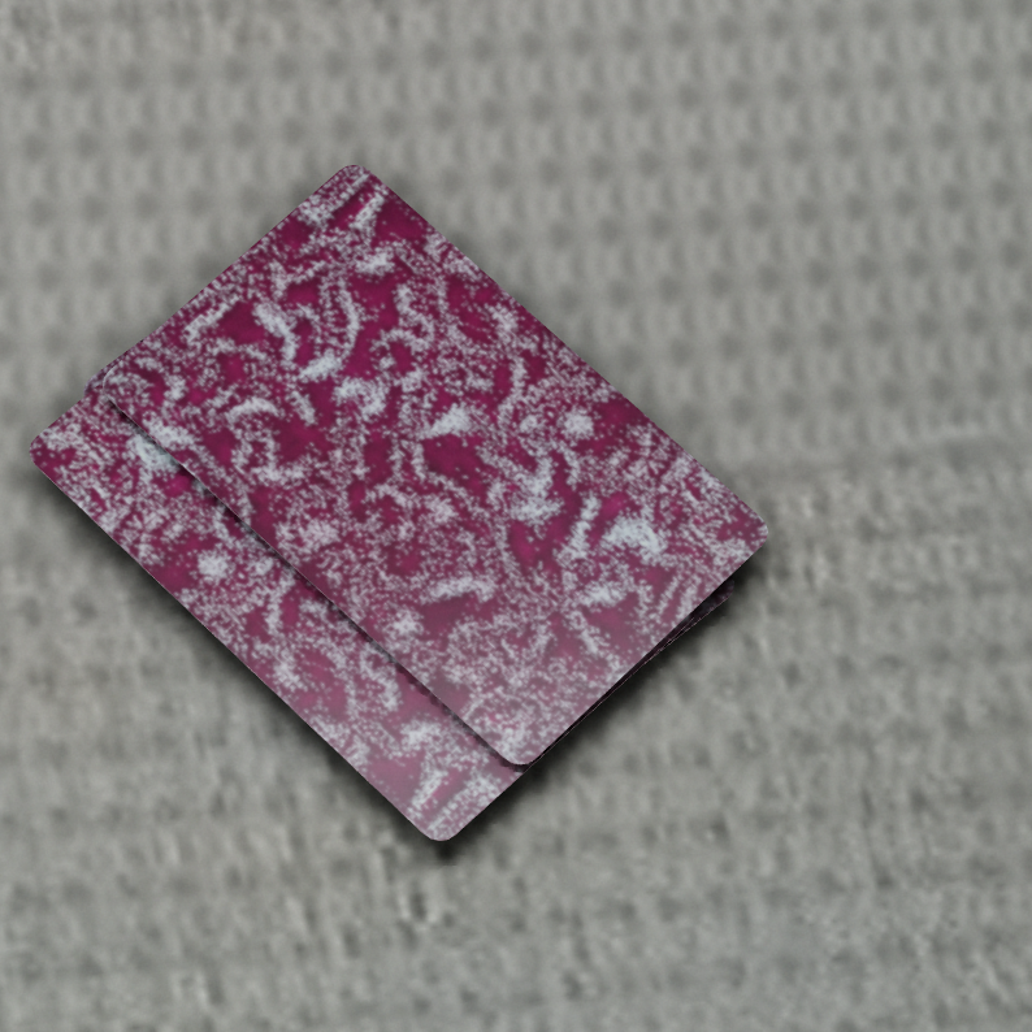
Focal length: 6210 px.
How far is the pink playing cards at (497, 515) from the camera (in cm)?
93.7
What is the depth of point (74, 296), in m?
0.929
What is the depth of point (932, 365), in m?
0.941
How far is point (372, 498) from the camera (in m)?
0.910
